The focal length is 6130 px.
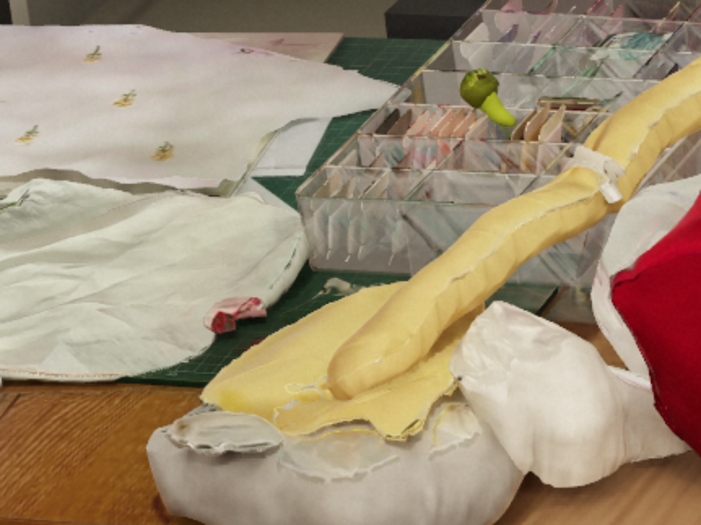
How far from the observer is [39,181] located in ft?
10.981

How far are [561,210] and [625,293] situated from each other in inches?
6.95

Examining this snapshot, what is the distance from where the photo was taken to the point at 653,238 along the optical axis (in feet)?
9.810

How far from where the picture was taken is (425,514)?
2.882 m

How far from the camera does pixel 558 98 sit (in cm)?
331.0

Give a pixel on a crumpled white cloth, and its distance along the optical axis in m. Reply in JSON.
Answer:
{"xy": [531, 361], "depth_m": 2.920}

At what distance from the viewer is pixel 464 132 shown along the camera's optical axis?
3.276 m

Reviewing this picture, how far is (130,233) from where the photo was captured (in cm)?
327.5

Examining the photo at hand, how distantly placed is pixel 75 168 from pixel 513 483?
0.537 metres

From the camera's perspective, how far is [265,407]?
2.962 metres

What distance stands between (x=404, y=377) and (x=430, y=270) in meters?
0.082

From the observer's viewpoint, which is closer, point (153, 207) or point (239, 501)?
point (239, 501)

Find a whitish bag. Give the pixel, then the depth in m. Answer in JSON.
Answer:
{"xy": [264, 472], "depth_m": 2.909}

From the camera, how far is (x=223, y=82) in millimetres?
3472

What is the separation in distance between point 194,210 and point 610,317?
0.363m

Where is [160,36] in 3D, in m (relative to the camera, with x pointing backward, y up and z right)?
(-3.549, 0.131, -0.110)

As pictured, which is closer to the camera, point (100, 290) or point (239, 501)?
point (239, 501)

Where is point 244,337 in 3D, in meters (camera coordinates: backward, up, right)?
(-3.155, -0.039, -0.054)
